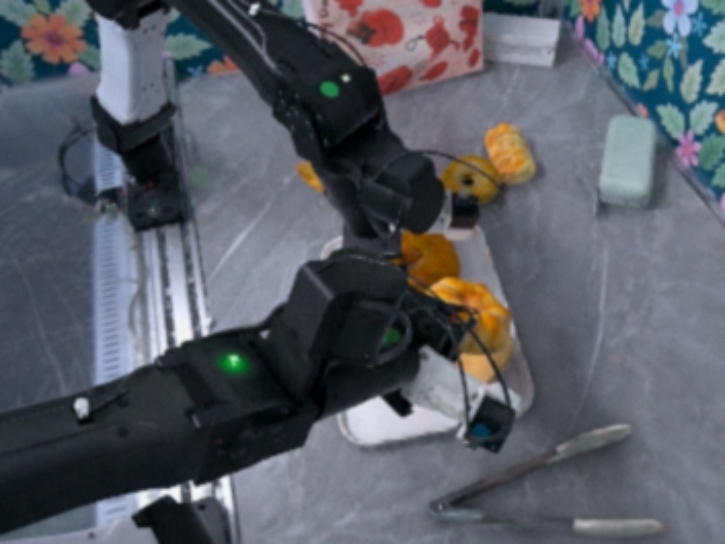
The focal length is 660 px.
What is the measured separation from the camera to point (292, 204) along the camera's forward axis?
0.970 m

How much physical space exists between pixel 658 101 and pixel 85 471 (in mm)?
976

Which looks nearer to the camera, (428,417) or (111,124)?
(428,417)

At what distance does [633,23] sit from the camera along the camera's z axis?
1034mm

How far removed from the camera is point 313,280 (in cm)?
42.3

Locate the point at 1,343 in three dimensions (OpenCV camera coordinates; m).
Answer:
(-0.416, 0.085, 0.853)

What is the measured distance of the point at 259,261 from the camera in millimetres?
906

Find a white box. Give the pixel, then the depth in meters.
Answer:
(500, 40), 1.120 meters

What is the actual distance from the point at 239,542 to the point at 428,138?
0.642 m

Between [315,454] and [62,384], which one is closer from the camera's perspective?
[315,454]

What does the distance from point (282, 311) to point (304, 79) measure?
214mm

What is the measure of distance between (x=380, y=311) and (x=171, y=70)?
0.927 meters

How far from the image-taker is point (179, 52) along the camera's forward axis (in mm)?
1224

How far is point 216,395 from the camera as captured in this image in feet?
1.353

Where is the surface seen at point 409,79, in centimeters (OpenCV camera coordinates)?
(8.3, -32.3, 110.2)

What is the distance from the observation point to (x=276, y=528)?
2.220 feet

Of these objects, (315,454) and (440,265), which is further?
(440,265)

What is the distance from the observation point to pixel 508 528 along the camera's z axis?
644 mm
